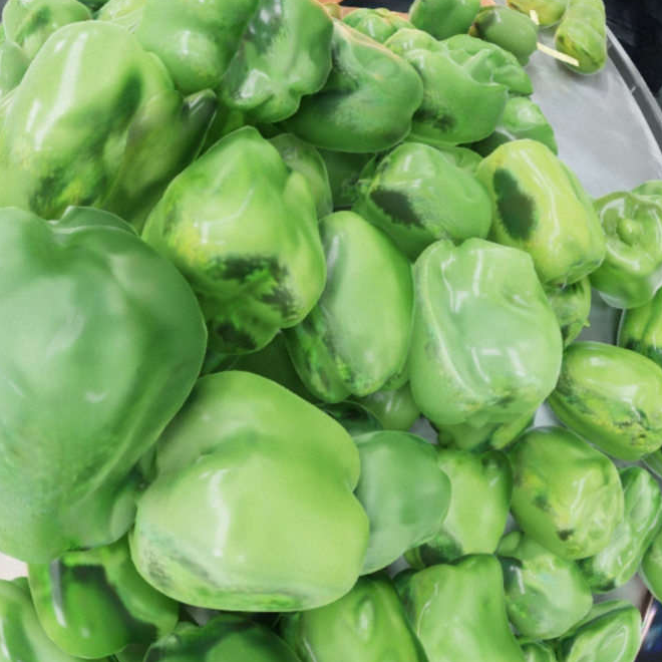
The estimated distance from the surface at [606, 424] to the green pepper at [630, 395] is 2.7 cm.
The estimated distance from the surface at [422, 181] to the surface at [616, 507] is 22.7 cm.
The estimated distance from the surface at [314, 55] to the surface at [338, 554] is 19.8 cm.
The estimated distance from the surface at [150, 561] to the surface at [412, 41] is 31.7 cm.
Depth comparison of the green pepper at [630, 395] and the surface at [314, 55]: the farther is the green pepper at [630, 395].
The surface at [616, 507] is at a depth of 18.9 cm.
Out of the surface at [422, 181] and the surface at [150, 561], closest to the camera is the surface at [150, 561].
